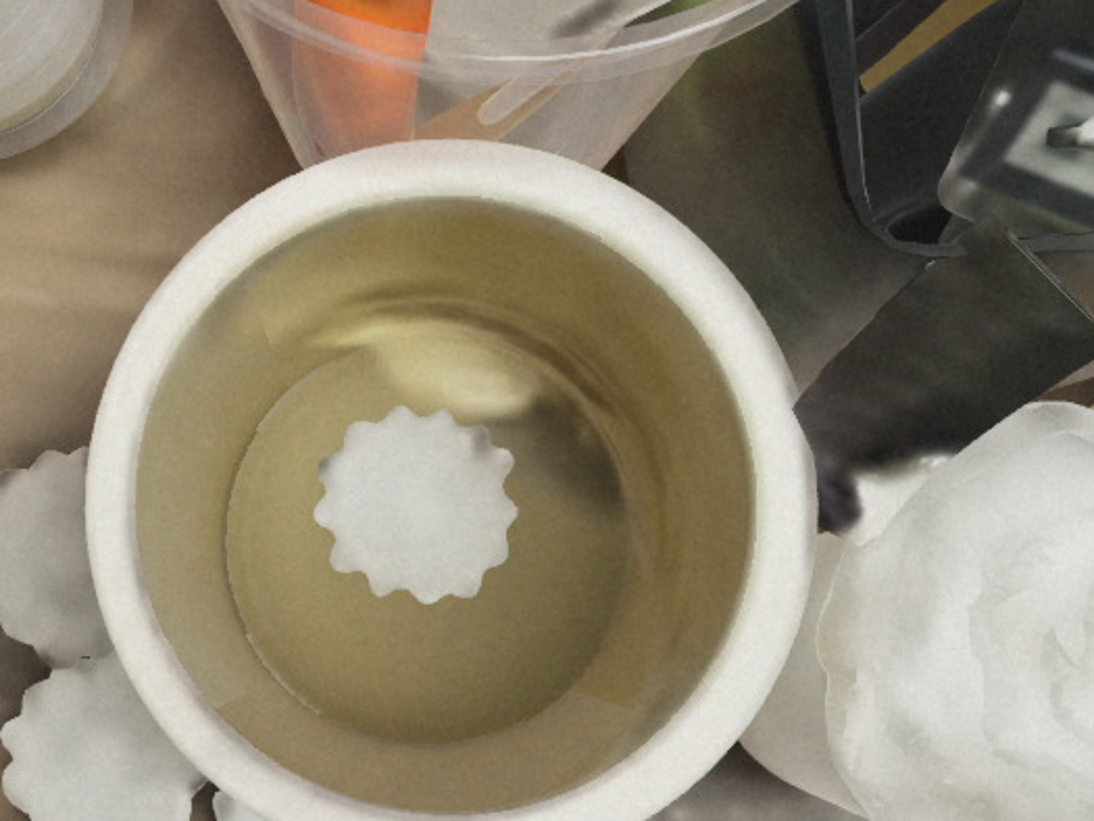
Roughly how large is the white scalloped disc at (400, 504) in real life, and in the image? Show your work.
Real size ≈ 3.0 cm
Edges: (319, 500), (516, 510)
Size in the image = √((516 − 319)² + (510 − 500)²) = 197 px
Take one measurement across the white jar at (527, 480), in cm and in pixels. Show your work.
Real size ≈ 7.8 cm
Edges: (85, 480), (816, 480)
Size in the image = 816 − 85 = 731 px
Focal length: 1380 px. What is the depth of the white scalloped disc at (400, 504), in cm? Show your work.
Distance = focal length × real size / size in the image = 1380 × 3.0 / 197 = 21.0 cm
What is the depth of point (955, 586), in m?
0.142
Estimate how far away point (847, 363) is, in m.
0.143
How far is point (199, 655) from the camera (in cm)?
15.8
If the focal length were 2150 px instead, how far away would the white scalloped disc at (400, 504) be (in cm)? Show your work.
Distance = focal length × real size / size in the image = 2150 × 3.0 / 197 = 32.7 cm
